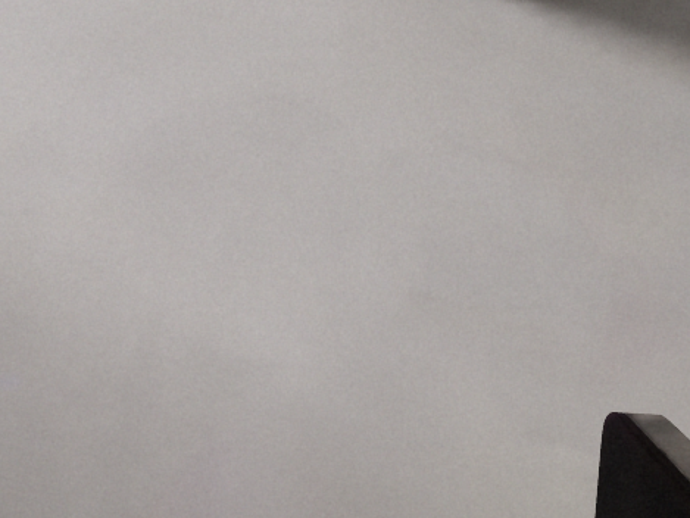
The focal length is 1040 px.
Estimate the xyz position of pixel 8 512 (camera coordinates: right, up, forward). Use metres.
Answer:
(-0.098, -0.074, 0.300)

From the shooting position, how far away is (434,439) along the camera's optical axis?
0.350 metres

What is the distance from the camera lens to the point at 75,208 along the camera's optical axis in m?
0.354

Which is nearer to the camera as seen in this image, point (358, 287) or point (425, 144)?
point (358, 287)

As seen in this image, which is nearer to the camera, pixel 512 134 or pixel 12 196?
pixel 12 196

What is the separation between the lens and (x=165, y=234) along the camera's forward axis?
35.9 cm

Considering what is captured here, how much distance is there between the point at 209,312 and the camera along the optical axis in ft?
1.145

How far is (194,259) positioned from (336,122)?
0.085 meters

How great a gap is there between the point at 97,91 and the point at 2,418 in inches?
5.13

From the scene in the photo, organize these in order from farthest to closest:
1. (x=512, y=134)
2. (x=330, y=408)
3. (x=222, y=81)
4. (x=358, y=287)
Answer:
(x=512, y=134), (x=222, y=81), (x=358, y=287), (x=330, y=408)

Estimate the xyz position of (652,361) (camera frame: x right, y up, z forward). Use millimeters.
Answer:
(111, -37, 389)

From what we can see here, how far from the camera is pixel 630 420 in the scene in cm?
12.8

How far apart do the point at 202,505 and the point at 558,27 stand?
0.267 meters

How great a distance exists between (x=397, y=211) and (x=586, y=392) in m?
0.092

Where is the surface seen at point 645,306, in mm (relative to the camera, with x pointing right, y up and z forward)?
(111, -18, 401)

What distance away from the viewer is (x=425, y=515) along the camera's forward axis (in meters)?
0.336

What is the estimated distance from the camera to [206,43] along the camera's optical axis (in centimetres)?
40.5

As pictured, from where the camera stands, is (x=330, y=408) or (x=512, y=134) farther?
(x=512, y=134)

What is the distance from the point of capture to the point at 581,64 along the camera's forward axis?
1.494ft

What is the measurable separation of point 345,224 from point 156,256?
0.071 metres

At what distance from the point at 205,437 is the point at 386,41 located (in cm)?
18.9

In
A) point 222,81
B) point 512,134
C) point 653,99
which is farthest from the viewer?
point 653,99

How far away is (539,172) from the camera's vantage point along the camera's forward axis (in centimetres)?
41.9
